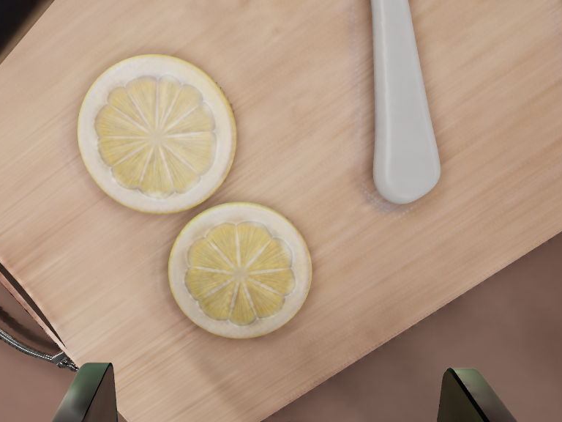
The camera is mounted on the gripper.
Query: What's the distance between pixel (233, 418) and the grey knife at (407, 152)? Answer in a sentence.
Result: The grey knife at (407, 152) lies at a distance from pixel (233, 418) of about 0.138 m.
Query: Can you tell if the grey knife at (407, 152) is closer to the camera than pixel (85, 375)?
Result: no
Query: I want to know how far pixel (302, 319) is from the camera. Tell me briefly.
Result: The z-distance from the camera to pixel (302, 319) is 0.212 m.
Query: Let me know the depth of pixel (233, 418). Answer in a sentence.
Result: The distance between the camera and pixel (233, 418) comes out to 0.222 m.
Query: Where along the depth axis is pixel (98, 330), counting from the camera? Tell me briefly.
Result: Looking through the camera, pixel (98, 330) is about 0.207 m away.
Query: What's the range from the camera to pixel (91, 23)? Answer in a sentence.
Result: The distance between the camera and pixel (91, 23) comes out to 0.178 m.
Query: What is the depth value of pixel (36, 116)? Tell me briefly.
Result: The z-distance from the camera to pixel (36, 116) is 0.184 m.
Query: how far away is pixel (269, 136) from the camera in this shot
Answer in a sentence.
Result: From the viewpoint of this photo, pixel (269, 136) is 0.192 m away.
